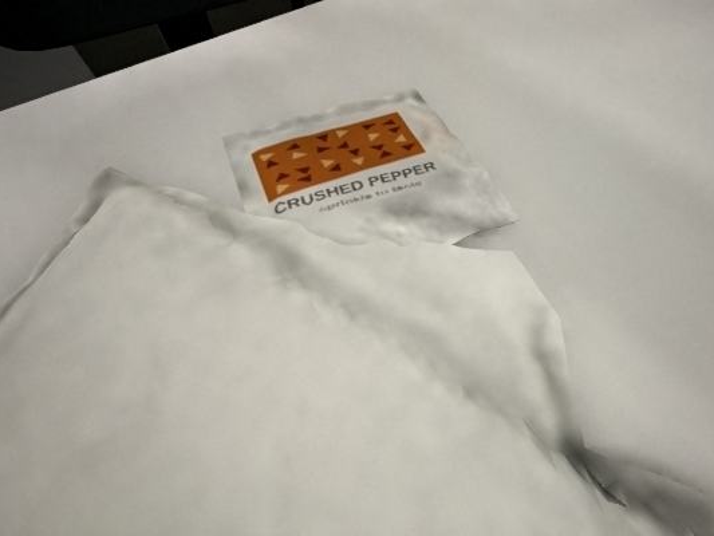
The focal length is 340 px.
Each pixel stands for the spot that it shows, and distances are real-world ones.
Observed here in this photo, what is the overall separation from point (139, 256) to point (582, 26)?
16.7cm

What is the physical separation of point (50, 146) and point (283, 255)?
3.20 inches

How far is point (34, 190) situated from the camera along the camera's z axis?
0.299ft

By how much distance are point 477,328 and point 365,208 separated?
0.122 feet

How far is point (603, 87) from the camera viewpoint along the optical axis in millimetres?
104

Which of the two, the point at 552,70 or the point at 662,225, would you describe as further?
the point at 552,70

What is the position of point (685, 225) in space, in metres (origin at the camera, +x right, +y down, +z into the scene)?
(0.081, -0.010, 0.076)

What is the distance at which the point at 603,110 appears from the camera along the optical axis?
0.10 metres

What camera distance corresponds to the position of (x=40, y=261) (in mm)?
76

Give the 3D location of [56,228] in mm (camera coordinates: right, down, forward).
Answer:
(-70, -9, 85)

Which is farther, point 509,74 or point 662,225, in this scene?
point 509,74

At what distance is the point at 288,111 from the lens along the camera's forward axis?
103 millimetres

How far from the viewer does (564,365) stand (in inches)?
2.38

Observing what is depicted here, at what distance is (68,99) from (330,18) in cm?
9.2

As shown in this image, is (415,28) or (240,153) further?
(415,28)

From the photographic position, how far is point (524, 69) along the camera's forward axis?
111 mm

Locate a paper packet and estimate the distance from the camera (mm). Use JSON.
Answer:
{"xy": [397, 149], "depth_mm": 88}

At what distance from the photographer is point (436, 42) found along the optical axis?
0.395 ft
